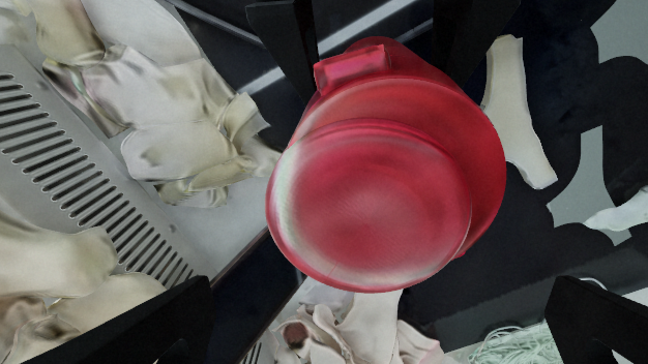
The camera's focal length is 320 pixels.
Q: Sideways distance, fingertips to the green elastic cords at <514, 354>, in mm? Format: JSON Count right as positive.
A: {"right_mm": 206}
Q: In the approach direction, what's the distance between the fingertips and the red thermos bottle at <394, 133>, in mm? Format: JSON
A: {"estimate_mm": 14}
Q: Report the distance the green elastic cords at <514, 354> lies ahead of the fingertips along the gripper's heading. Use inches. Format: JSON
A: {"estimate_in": 8.7}
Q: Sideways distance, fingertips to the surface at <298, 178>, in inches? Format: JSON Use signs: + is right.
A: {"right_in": -0.9}
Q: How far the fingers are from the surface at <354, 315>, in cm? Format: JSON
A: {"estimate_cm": 30.0}
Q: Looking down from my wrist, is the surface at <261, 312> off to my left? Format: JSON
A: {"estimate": true}
